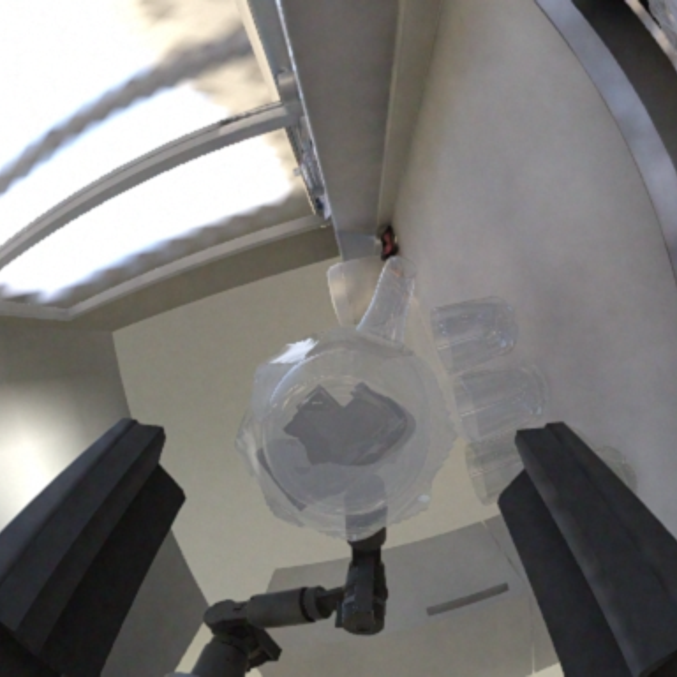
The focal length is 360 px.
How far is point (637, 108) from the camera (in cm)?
11.8
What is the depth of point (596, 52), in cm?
12.3
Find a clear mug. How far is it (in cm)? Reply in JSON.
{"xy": [367, 418], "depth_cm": 9.4}
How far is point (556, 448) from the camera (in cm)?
6.1
